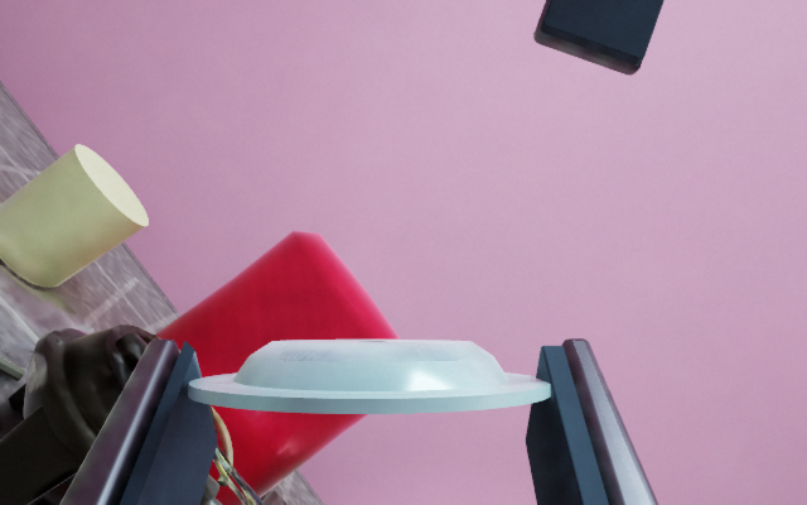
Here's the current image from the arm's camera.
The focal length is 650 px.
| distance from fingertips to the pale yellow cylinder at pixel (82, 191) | 0.42 meters |
